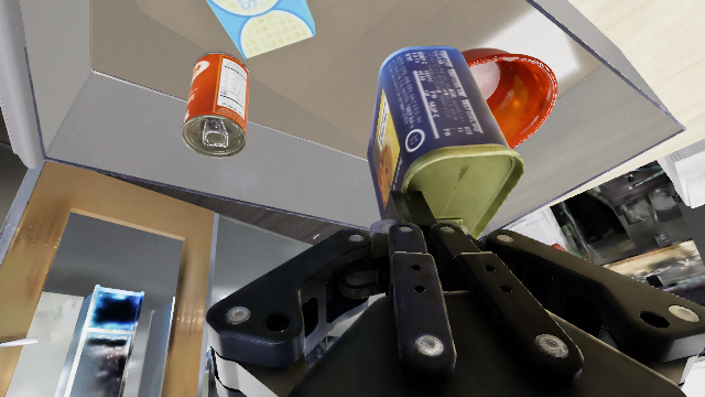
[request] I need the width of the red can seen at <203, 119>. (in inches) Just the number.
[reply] 2.0
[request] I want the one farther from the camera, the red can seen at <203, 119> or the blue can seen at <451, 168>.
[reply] red can
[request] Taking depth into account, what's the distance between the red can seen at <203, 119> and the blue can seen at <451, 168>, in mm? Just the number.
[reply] 225
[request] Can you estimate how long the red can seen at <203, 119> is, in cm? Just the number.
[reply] 9.8
